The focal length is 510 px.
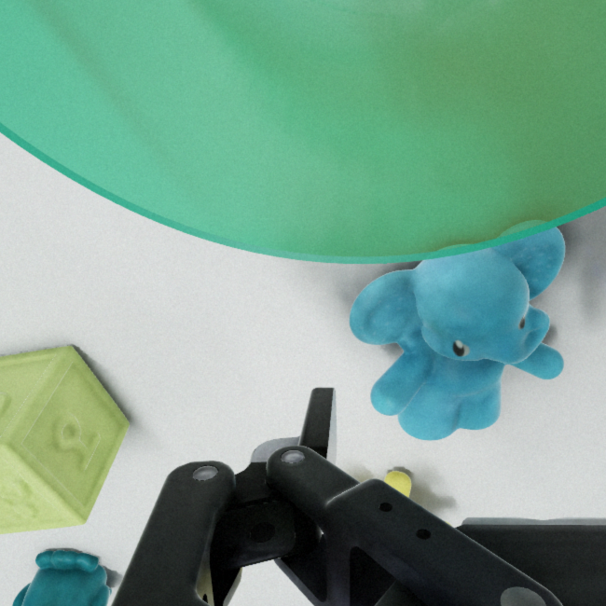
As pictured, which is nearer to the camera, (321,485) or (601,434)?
(321,485)

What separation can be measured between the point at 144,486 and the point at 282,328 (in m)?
0.147

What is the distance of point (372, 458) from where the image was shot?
0.263 meters

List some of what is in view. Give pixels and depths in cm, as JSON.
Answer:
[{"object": "teal toy animal", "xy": [80, 587], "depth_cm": 33.9}, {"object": "blue toy", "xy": [436, 308], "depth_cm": 16.0}]

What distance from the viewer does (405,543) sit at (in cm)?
7.8

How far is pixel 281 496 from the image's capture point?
4.26 inches

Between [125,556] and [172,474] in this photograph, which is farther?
[125,556]

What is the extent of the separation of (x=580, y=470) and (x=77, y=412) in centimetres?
24.8

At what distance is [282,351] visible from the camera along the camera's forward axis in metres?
0.222

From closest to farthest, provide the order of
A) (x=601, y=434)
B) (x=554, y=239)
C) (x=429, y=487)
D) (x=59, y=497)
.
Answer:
(x=554, y=239) → (x=59, y=497) → (x=601, y=434) → (x=429, y=487)

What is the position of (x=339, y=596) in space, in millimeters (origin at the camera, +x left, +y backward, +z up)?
(-7, -94, -55)

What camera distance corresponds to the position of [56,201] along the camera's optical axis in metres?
0.188

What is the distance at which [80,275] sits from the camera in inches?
8.15

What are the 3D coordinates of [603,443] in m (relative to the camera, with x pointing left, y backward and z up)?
(-0.151, -0.242, -0.071)

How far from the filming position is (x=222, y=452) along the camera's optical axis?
270 millimetres

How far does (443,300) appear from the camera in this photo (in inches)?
6.23

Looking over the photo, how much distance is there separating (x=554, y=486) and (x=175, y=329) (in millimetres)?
216

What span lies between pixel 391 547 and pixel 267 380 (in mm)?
159
